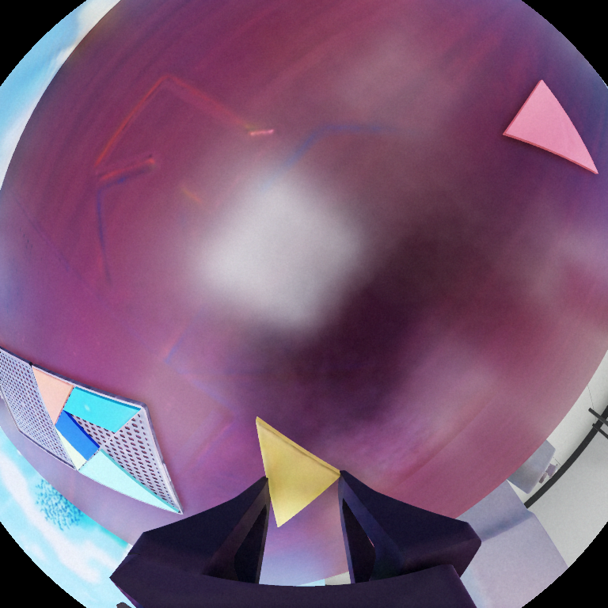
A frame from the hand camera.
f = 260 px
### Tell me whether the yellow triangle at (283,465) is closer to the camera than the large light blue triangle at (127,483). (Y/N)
Y.

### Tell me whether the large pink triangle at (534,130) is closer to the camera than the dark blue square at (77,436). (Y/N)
Y.

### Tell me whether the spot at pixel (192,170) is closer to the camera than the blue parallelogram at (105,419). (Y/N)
Y.

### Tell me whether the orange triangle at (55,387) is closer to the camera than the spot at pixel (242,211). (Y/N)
N.

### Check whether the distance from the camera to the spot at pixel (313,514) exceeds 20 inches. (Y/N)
N.

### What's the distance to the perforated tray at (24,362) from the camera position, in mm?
136 millimeters.

